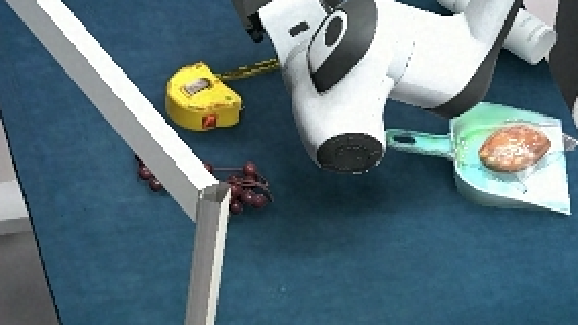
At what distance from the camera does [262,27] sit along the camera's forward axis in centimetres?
429.1

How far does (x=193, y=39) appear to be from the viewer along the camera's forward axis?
15.060ft

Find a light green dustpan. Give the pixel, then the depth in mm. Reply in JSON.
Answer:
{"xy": [495, 191], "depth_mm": 4455}

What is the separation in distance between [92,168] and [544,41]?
53.9cm

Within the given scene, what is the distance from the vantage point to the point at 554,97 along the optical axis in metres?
4.57

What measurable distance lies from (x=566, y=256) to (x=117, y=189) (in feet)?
1.59

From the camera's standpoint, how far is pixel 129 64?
4.55 meters

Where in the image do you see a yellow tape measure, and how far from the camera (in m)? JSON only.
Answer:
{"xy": [190, 86], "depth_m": 4.484}

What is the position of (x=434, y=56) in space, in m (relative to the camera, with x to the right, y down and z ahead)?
(0.147, -0.108, 4.180)

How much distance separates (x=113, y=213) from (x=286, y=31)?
0.29 meters

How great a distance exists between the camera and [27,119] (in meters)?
4.48

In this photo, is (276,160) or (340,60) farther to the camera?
(276,160)

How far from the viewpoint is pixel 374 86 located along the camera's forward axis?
13.671 ft

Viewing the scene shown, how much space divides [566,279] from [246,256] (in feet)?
1.12

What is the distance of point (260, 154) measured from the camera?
4470 millimetres

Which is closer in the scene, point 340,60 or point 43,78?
point 340,60

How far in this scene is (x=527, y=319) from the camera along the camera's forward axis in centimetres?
432.6

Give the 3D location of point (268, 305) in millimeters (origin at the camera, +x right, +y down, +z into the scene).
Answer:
(-21, 150, 4312)

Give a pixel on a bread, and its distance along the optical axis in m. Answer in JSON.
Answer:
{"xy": [511, 150], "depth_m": 4.446}
